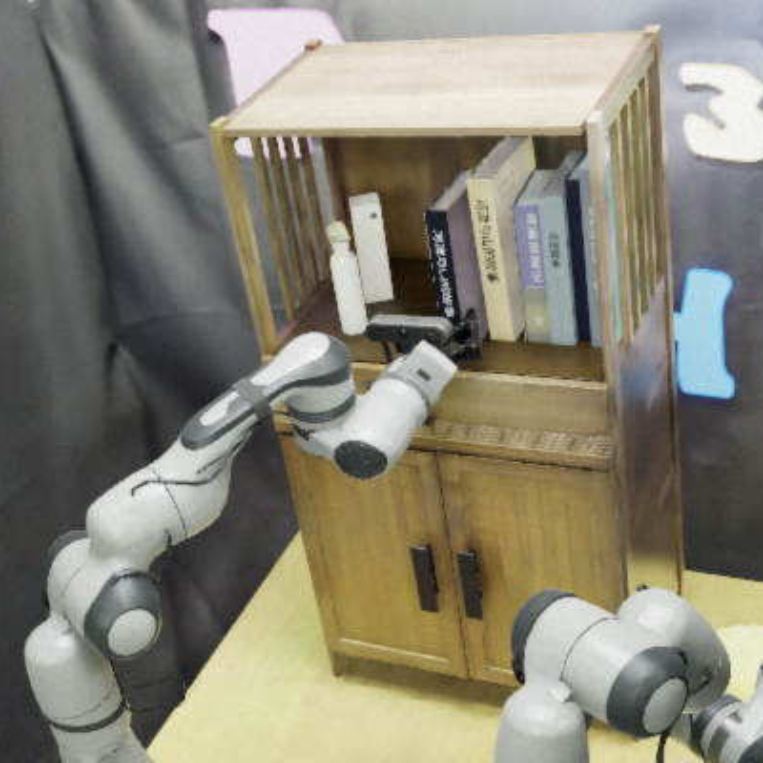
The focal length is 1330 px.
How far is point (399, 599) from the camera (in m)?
2.309
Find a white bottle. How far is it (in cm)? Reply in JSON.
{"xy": [348, 281], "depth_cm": 209.0}
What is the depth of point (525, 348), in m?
2.000
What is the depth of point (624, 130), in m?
1.826
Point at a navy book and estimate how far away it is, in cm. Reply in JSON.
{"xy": [578, 290], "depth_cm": 194.0}
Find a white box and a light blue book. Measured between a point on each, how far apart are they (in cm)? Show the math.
White box: at (367, 235), depth ≈ 215.5 cm
Light blue book: at (557, 243), depth ≈ 189.7 cm
Offset across the image ≈ 25.0 cm
Depth offset = 215.5 - 189.7 = 25.8 cm
Total distance = sqrt(offset across the image^2 + depth offset^2) = sqrt(25.0^2 + 25.8^2) = 35.9 cm
